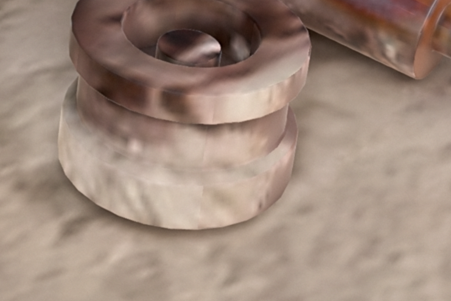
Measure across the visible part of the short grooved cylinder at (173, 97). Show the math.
Real size ≈ 9.9 cm
Edge pixels: (72, 82), (295, 117)
Size in the image = √((295 - 72)² + (117 - 82)²) = 226 px
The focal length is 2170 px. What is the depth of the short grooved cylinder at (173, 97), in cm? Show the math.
Distance from the camera = focal length × real size / size in the image = 2170 × 9.9 / 226 = 95.1 cm
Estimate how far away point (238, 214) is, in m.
0.913
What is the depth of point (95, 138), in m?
0.911
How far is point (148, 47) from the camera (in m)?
0.948
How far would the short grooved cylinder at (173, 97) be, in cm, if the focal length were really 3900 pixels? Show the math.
Distance from the camera = focal length × real size / size in the image = 3900 × 9.9 / 226 = 170.8 cm
